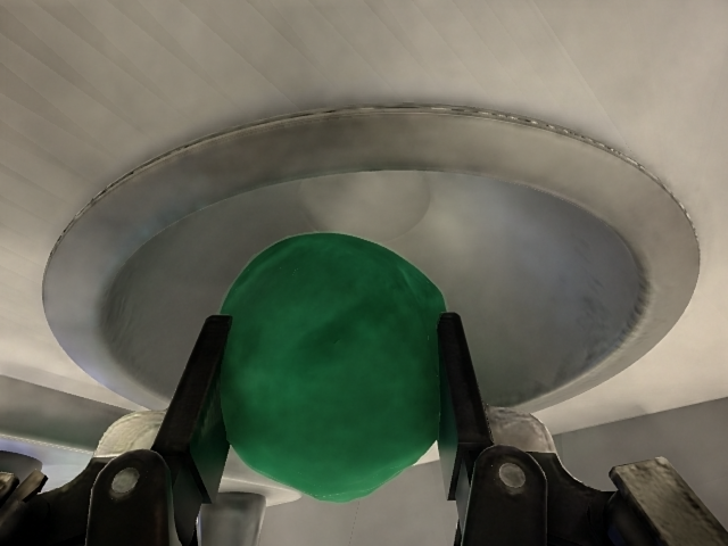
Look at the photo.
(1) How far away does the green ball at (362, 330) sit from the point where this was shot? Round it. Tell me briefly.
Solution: The green ball at (362, 330) sits about 0.09 m away.
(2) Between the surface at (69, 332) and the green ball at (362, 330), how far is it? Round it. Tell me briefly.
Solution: I get 0.07 m.
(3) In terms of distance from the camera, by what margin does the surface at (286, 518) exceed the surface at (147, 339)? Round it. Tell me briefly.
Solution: 0.14 m.
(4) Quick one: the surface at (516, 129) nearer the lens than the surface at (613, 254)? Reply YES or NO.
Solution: YES.
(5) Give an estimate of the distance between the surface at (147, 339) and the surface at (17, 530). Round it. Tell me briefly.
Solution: Somewhere around 0.07 m.
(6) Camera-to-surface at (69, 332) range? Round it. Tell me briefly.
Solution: Looks like 0.11 m.
